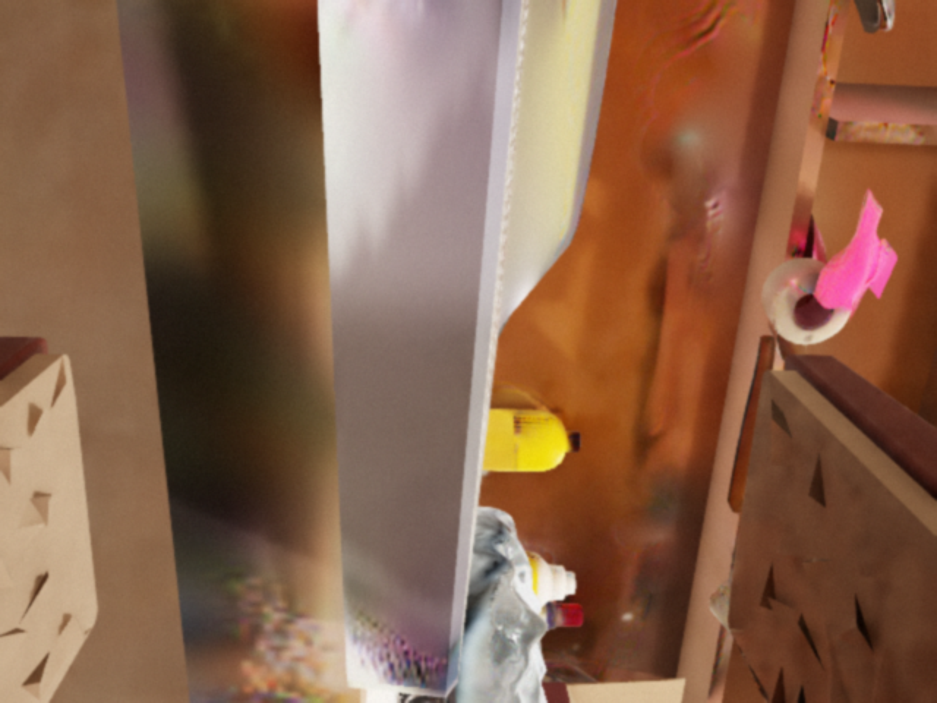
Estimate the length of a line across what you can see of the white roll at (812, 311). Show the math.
True size ≈ 7.8 cm
Opposite edges: (777, 267), (831, 336)
Size in pixels = √((831 − 777)² + (336 − 267)²) = 88 px
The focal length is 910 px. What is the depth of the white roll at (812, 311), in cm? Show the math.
Distance = focal length × true size ÷ size in pixels = 910 × 7.8 ÷ 88 = 80.7 cm
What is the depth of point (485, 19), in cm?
7.4
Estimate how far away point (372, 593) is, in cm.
11.8
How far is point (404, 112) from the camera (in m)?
0.079
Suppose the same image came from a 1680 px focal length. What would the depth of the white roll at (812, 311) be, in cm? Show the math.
Distance = focal length × true size ÷ size in pixels = 1680 × 7.8 ÷ 88 = 148.9 cm
